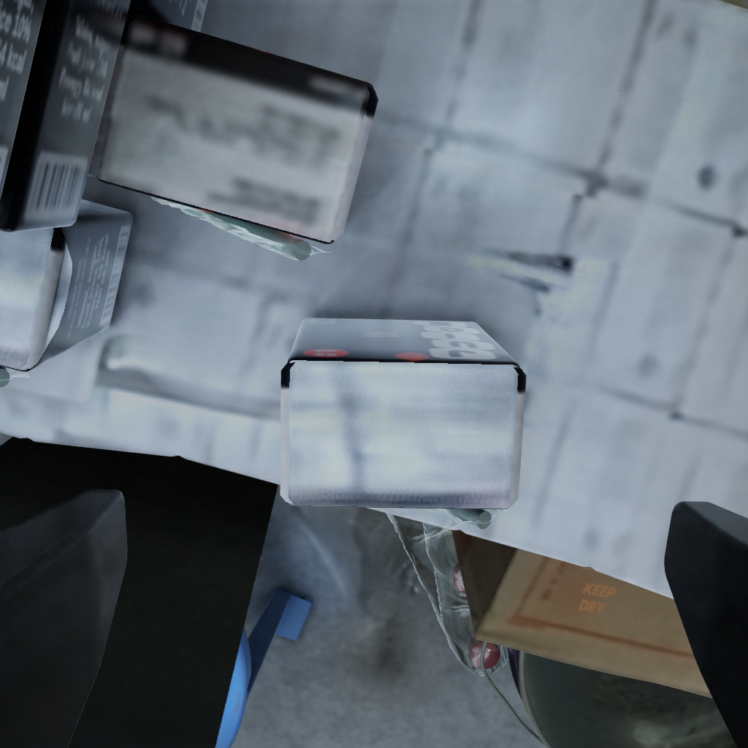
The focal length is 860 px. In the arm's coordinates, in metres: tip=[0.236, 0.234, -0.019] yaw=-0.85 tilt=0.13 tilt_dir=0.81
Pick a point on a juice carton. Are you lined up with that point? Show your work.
Juice carton: pixel (355, 383)
Where the gripper would land: (381, 413)
Offset right in the image ≈ -0.006 m
Offset up in the image ≈ 0.007 m
Image right, in the arm's axes = (cos(yaw), sin(yaw)) = (cos(-0.85), sin(-0.85)) = (0.660, -0.751)
Image up, in the arm's axes = (-sin(yaw), cos(yaw)) = (0.751, 0.660)
Move = offset right * image right + offset up * image up = -0.006 * (0.660, -0.751) + 0.007 * (0.751, 0.660) = (0.001, 0.009) m
Goal = tip + move = (0.236, 0.234) + (0.001, 0.009) = (0.237, 0.243) m
Distance to move = sqrt(0.001^2 + 0.009^2) = 0.009 m
Lined up (within 0.02 m)? 0.009 < 0.02, so yes
